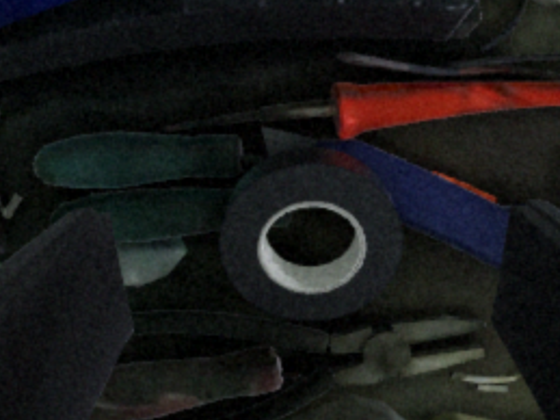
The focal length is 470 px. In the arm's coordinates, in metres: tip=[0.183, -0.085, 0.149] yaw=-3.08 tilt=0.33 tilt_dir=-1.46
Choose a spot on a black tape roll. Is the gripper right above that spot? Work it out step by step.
Black tape roll: at (303, 293)
Going straight down, the gripper lands at: (315, 227)
Error right in the image: about -0.006 m
Error up in the image: about -0.030 m
Image right, in the arm's axes = (cos(yaw), sin(yaw)) = (cos(-3.08), sin(-3.08)) = (-0.998, -0.062)
Image up, in the arm's axes = (-sin(yaw), cos(yaw)) = (0.062, -0.998)
Move = error right * image right + error up * image up = -0.006 * (-0.998, -0.062) + (-0.030) * (0.062, -0.998) = (0.004, 0.030) m
Goal = tip + move = (0.183, -0.085) + (0.004, 0.030) = (0.187, -0.055) m
Length of the move = sqrt(0.004^2 + 0.030^2) = 0.030 m
Lined up (within 0.02 m)? 0.030 >= 0.02, so no
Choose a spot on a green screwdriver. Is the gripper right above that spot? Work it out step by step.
Green screwdriver: at (102, 159)
Going straight down, the gripper lands at: (315, 227)
Error right in the image: about -0.102 m
Error up in the image: about 0.037 m
Image right, in the arm's axes = (cos(yaw), sin(yaw)) = (cos(-3.08), sin(-3.08)) = (-0.998, -0.062)
Image up, in the arm's axes = (-sin(yaw), cos(yaw)) = (0.062, -0.998)
Move = error right * image right + error up * image up = -0.102 * (-0.998, -0.062) + 0.037 * (0.062, -0.998) = (0.104, -0.031) m
Goal = tip + move = (0.183, -0.085) + (0.104, -0.031) = (0.287, -0.116) m
Length of the move = sqrt(0.104^2 + (-0.031)^2) = 0.109 m
Lined up (within 0.02 m)? 0.109 >= 0.02, so no
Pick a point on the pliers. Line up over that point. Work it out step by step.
Pliers: at (381, 347)
Going straight down, the gripper lands at: (315, 227)
Error right in the image: about 0.032 m
Error up in the image: about -0.060 m
Image right, in the arm's axes = (cos(yaw), sin(yaw)) = (cos(-3.08), sin(-3.08)) = (-0.998, -0.062)
Image up, in the arm's axes = (-sin(yaw), cos(yaw)) = (0.062, -0.998)
Move = error right * image right + error up * image up = 0.032 * (-0.998, -0.062) + (-0.060) * (0.062, -0.998) = (-0.036, 0.058) m
Goal = tip + move = (0.183, -0.085) + (-0.036, 0.058) = (0.147, -0.027) m
Length of the move = sqrt((-0.036)^2 + 0.058^2) = 0.068 m
Lined up before moving (within 0.02 m)? 0.068 >= 0.02, so no
